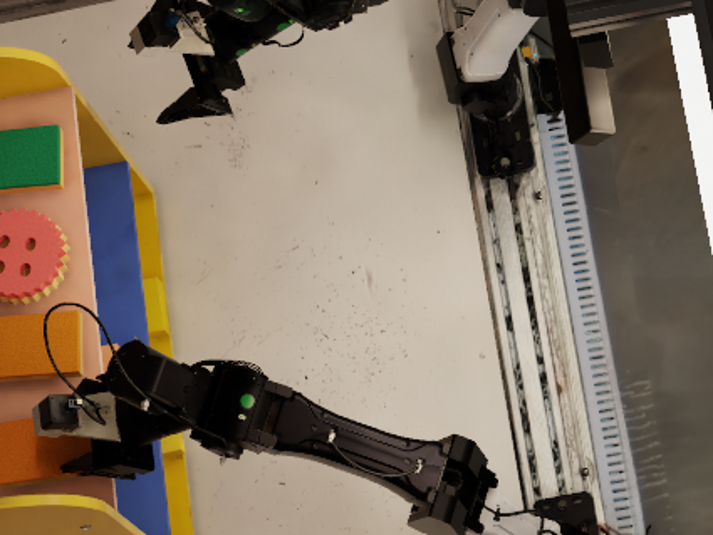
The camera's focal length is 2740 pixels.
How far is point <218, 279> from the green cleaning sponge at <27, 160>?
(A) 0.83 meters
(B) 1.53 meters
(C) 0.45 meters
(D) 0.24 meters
(C)

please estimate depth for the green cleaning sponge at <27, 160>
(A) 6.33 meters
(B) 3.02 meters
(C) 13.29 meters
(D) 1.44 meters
(B)

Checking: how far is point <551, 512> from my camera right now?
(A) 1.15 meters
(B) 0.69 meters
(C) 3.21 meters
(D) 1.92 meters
(C)

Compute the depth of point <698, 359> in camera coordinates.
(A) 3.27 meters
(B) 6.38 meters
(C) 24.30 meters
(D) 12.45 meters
(A)

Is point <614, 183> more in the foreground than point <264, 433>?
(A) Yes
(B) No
(B)

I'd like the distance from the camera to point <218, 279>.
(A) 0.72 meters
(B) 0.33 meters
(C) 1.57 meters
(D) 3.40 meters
(D)

